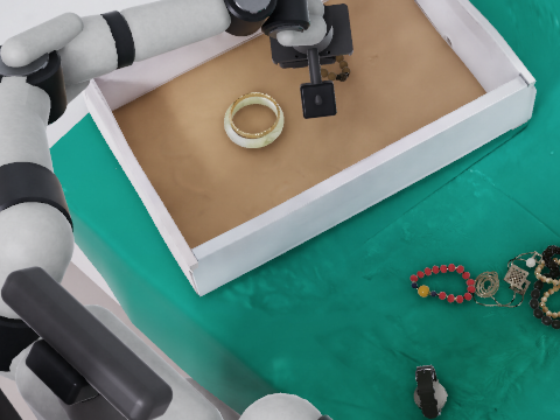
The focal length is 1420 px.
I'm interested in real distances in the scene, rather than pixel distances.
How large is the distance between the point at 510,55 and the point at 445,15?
0.140 m

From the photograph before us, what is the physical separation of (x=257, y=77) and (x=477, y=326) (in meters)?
0.466

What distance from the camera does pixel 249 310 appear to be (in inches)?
69.98

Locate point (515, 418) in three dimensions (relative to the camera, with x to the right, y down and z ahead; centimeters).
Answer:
(27.9, 24.7, 168.7)

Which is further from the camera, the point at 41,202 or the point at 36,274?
the point at 41,202

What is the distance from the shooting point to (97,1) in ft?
6.661

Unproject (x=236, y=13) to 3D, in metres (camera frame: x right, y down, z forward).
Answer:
(-0.050, -0.223, 1.604)

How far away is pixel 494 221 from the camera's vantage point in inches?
71.34

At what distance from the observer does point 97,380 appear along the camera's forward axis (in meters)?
1.155

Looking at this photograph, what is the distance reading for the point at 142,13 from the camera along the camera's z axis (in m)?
1.572

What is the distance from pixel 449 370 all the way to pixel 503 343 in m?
0.075

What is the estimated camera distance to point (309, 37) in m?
1.691

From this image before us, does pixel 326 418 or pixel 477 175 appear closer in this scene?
pixel 326 418

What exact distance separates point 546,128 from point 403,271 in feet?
0.915

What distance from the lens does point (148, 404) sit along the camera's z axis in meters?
1.136

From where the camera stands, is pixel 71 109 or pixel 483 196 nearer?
pixel 483 196

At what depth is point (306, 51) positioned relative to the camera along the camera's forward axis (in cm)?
175.9

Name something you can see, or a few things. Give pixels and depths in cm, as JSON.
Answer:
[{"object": "jade bangle", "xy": [245, 141], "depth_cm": 187.4}, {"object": "gold bead necklace", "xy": [555, 287], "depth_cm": 175.5}, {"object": "black bead bracelet", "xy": [532, 302], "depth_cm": 174.4}, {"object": "red bead bracelet", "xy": [450, 298], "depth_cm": 175.6}, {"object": "black strap wristwatch", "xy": [438, 396], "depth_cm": 170.0}]
